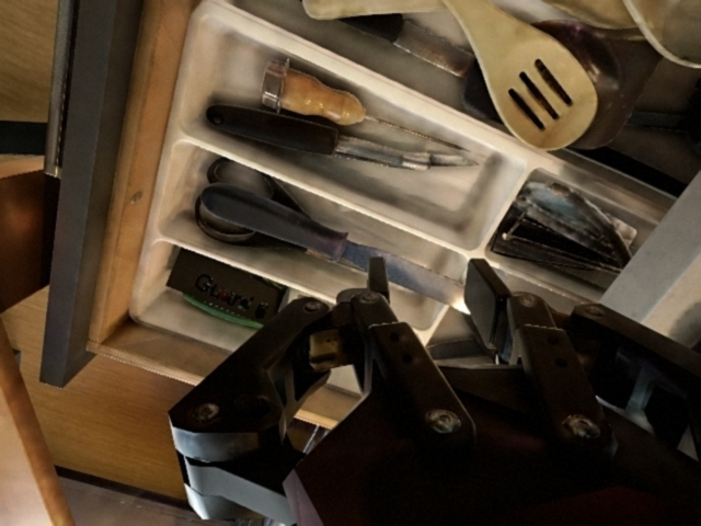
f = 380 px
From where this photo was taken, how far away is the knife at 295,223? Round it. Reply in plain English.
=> Depth: 33 cm.
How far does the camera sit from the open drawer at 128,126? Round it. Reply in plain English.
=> About 26 cm.
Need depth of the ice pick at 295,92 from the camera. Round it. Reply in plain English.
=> Roughly 30 cm from the viewpoint.
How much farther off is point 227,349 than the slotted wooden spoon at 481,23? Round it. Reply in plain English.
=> Roughly 13 cm.
